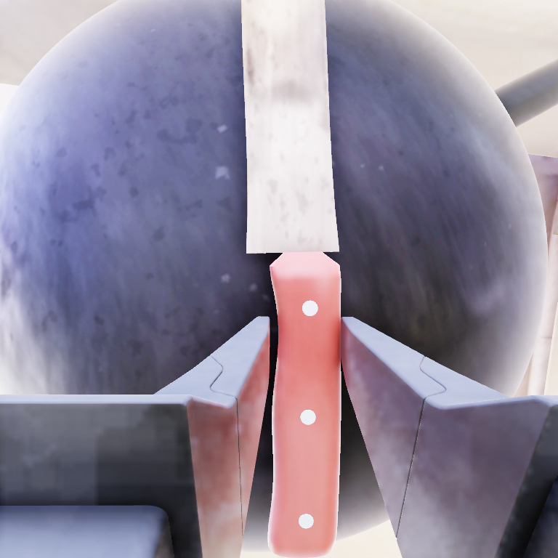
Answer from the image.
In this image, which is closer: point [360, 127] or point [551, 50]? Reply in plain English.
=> The closer one is point [360, 127].
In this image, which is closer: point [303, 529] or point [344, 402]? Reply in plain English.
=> The closer one is point [303, 529].
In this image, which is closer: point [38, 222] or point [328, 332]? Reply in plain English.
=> The closer one is point [328, 332].
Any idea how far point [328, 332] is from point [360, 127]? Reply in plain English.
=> It comes to 7.8 cm.
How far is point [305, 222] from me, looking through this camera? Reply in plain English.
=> That's 10.6 cm.
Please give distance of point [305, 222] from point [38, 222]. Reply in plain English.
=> About 10.3 cm apart.
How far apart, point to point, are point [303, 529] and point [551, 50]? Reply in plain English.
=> I get 42.7 cm.
